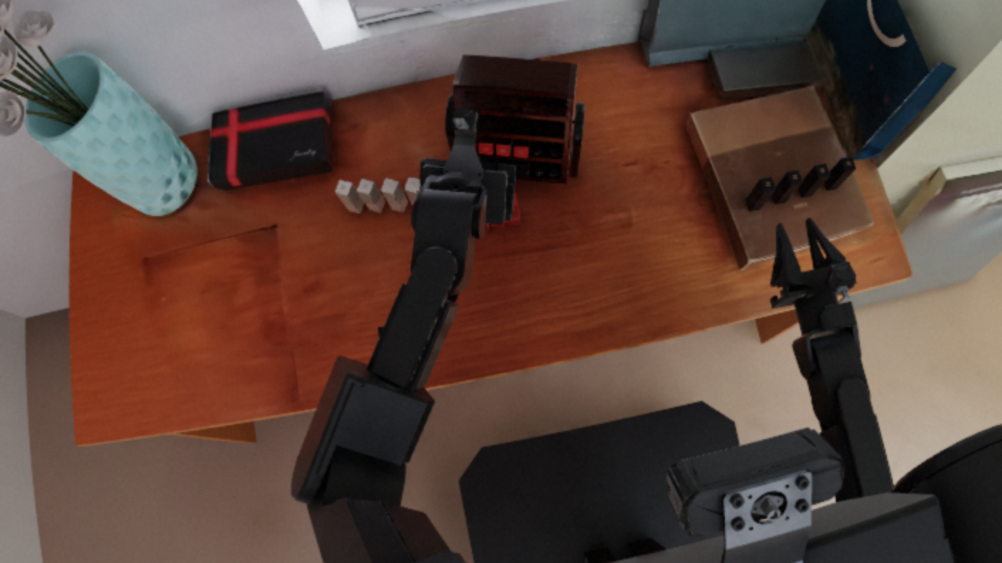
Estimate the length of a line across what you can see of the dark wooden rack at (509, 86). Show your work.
Real span ≈ 19.3 cm
Edge pixels: (446, 111), (584, 125)
Span in pixels = √((584 − 446)² + (125 − 111)²) = 139 px
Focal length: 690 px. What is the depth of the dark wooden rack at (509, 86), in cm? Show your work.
Distance = focal length × real span ÷ span in pixels = 690 × 19.3 ÷ 139 = 95.8 cm
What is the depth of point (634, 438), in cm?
142.2
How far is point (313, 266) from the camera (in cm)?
105.2
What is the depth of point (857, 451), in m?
0.716
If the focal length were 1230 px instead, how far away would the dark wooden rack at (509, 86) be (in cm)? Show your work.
Distance = focal length × real span ÷ span in pixels = 1230 × 19.3 ÷ 139 = 170.8 cm
